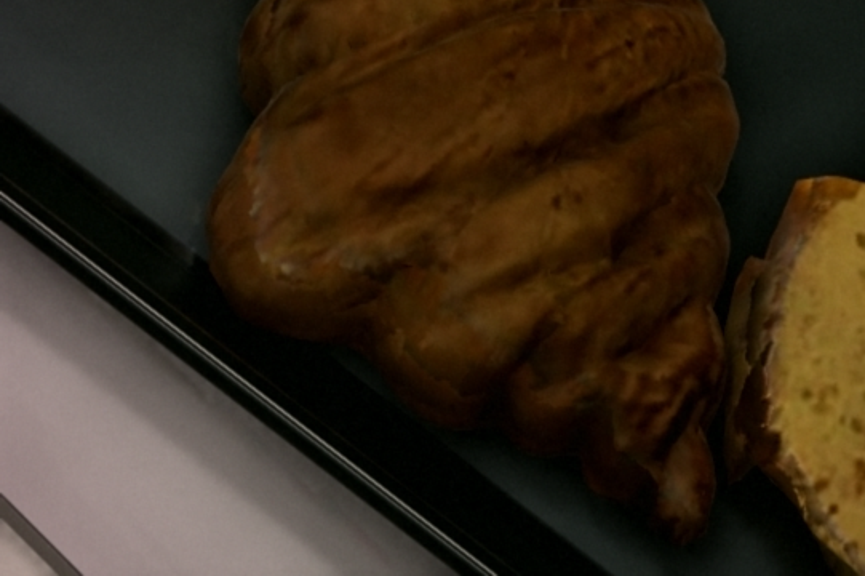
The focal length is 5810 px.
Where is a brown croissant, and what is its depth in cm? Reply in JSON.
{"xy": [480, 69], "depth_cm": 85.5}
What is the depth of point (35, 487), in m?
0.863
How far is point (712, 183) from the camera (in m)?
0.876
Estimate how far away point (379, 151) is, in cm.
85.0
